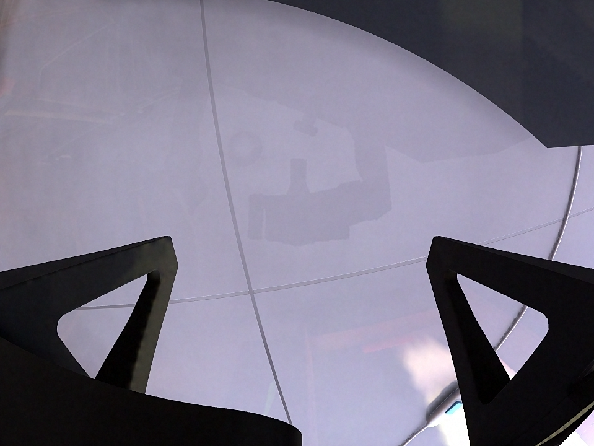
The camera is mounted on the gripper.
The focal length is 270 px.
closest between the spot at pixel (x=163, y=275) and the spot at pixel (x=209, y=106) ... spot at pixel (x=163, y=275)
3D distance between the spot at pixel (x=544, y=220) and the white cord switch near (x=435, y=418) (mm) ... 259
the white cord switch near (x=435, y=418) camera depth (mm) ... 234
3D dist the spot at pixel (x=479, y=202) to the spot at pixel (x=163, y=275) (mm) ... 249
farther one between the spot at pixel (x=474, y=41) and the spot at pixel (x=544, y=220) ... spot at pixel (x=544, y=220)
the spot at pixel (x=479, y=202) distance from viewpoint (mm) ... 210
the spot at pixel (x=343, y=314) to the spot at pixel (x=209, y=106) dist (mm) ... 208
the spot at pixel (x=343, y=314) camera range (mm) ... 224
